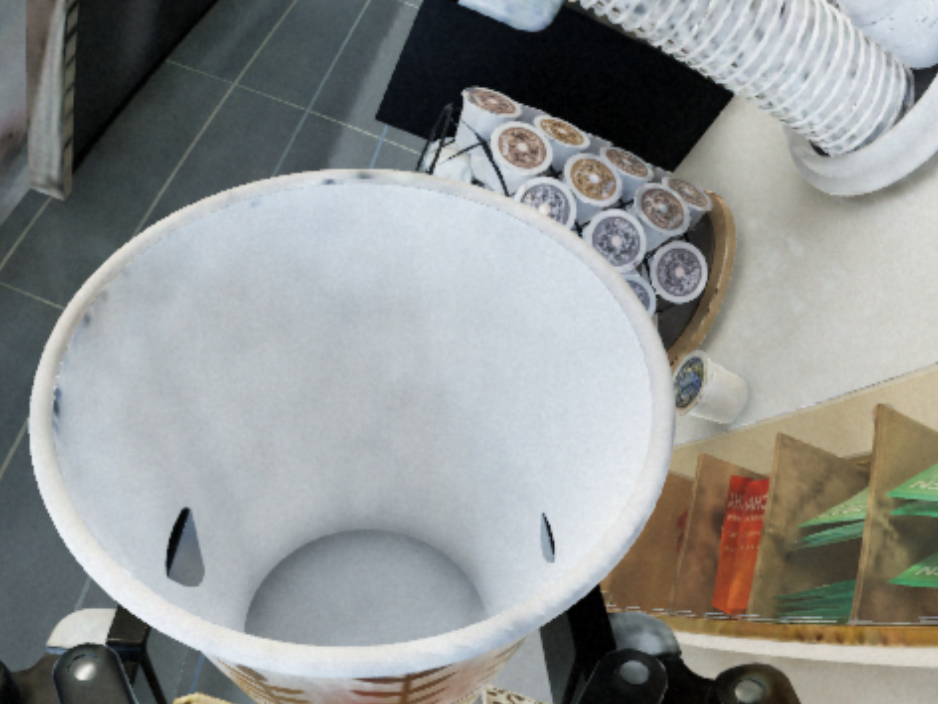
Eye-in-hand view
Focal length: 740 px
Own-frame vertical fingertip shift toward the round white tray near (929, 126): Up
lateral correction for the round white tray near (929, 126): Right
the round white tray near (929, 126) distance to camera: 14.0 inches
